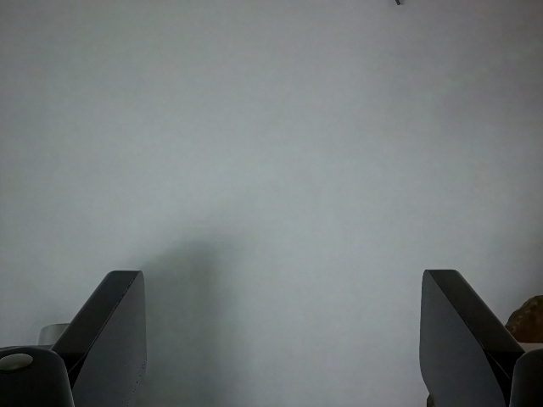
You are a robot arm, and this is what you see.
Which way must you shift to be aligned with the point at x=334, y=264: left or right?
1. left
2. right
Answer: 2
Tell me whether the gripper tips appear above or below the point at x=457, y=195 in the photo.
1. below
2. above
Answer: 1
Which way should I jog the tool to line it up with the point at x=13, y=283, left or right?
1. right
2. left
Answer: 2
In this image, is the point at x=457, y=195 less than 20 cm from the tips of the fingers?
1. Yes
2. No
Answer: 1
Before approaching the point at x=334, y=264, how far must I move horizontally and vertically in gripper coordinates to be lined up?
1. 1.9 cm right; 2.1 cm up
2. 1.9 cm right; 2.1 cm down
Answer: 2
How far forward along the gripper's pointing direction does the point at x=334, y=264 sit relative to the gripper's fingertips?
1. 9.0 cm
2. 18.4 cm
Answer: 1
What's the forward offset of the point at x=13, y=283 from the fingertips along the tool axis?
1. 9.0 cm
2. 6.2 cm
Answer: 2
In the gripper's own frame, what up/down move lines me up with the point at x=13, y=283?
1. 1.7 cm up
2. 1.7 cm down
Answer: 2
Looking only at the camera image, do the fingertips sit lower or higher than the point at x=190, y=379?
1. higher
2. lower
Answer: 1
